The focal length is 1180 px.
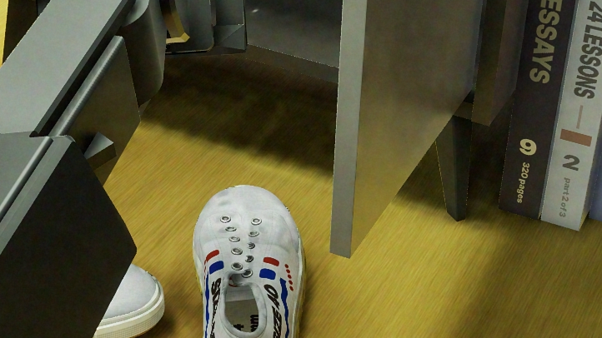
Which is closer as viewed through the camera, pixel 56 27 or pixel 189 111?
pixel 56 27

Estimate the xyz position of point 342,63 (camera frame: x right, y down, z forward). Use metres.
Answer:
(0.025, -0.065, 0.725)

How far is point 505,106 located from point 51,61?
71.9 centimetres

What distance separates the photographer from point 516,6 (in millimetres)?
959

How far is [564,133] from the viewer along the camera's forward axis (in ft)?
3.352

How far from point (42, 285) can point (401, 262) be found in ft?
1.759

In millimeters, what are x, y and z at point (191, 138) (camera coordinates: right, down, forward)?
(-109, -30, 1178)

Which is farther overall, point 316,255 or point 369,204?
point 316,255

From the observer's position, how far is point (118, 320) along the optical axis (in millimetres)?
896

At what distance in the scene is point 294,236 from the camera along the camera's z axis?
0.985 metres

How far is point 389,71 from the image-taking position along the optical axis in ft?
2.535

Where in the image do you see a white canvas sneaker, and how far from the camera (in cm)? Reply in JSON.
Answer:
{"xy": [258, 278], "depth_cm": 91.8}

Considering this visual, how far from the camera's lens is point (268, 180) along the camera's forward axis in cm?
112.1

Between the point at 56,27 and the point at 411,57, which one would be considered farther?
the point at 411,57

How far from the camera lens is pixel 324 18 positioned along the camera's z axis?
43.76 inches

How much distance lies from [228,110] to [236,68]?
0.089m

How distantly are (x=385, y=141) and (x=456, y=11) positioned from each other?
14.2 cm

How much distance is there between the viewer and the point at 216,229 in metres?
0.975
